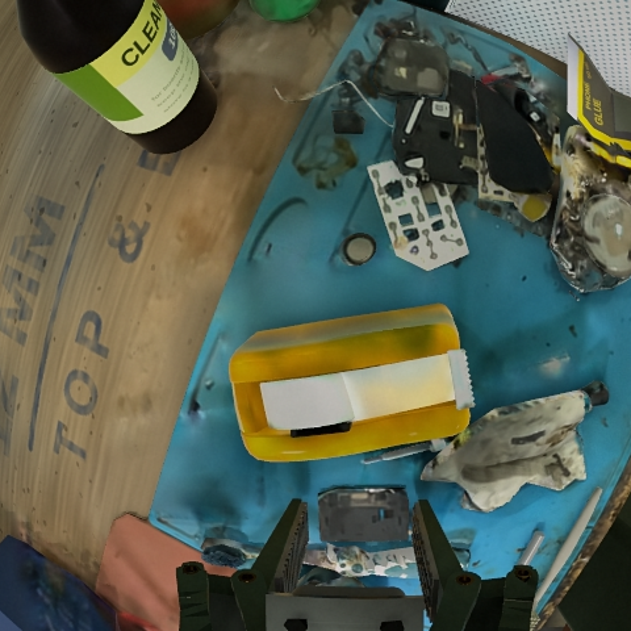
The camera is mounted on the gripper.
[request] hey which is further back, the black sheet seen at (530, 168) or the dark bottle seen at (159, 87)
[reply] The black sheet is the farther one.
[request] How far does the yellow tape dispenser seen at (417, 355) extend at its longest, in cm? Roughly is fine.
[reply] 10 centimeters, roughly.
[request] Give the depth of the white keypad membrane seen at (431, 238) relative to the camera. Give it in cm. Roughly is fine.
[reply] Somewhere near 21 centimeters.
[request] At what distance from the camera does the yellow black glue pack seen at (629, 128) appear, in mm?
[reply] Roughly 193 millimeters.
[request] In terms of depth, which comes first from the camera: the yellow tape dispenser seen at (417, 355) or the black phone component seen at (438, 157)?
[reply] The yellow tape dispenser is in front.
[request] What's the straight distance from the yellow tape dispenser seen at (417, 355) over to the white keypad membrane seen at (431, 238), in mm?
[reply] Estimated: 68 millimeters.
